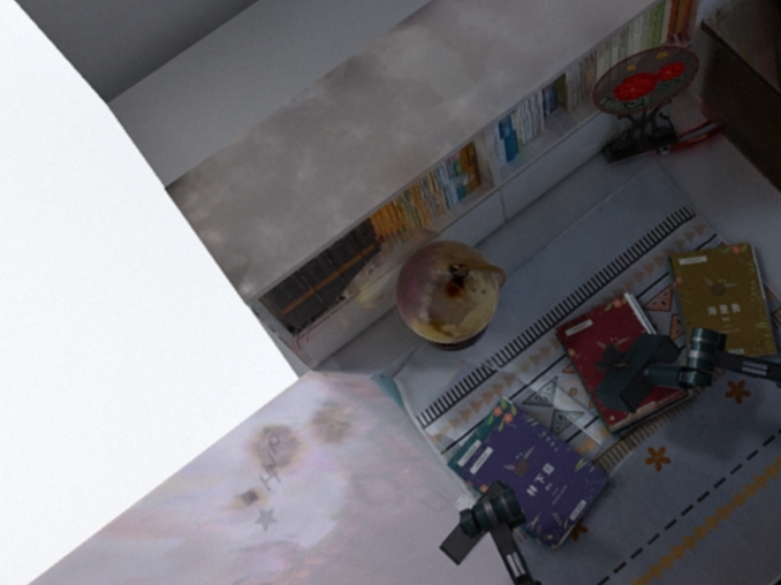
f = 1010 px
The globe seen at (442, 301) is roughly 0.2 m across.
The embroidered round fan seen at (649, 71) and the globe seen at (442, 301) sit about 0.6 m from each other.
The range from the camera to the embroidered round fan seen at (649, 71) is 1.9 m.
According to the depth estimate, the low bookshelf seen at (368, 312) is 2.0 m from the camera.
